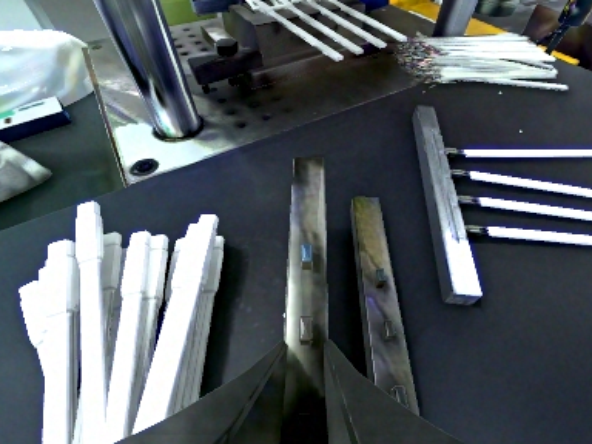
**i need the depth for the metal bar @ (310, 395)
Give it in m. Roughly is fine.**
0.09

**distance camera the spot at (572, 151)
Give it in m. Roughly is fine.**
0.23

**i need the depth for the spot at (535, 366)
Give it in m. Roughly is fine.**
0.14

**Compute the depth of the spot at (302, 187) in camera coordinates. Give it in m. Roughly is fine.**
0.14

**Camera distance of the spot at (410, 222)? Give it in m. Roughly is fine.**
0.20

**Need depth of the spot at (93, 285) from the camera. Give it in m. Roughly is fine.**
0.15

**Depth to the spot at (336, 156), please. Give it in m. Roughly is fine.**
0.25

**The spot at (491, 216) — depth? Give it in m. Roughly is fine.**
0.20

